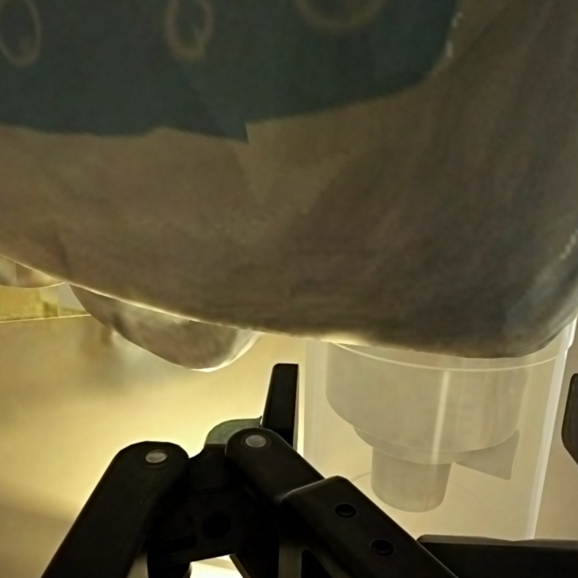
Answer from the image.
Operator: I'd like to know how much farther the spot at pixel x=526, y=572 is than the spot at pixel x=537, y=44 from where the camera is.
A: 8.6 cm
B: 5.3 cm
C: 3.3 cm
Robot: C
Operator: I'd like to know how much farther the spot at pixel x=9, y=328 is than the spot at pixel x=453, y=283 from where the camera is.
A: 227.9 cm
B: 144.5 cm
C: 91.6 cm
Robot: C
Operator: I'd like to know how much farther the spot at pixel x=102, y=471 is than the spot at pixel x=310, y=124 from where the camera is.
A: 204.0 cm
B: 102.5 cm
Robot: B
